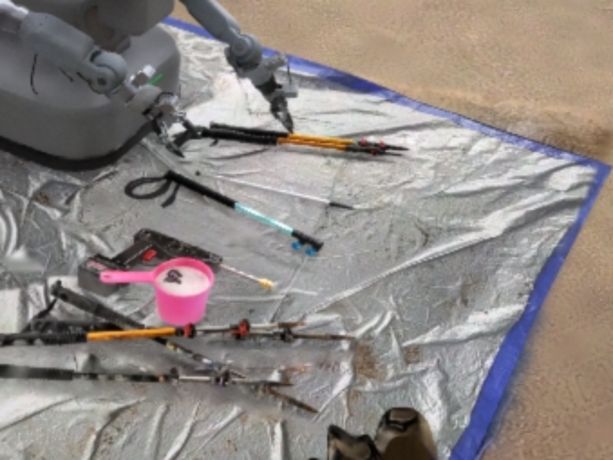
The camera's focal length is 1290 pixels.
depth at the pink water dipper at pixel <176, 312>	3.14 meters
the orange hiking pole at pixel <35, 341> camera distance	3.03 meters
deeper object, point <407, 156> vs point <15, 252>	point <407, 156>
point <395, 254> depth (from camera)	3.49 meters
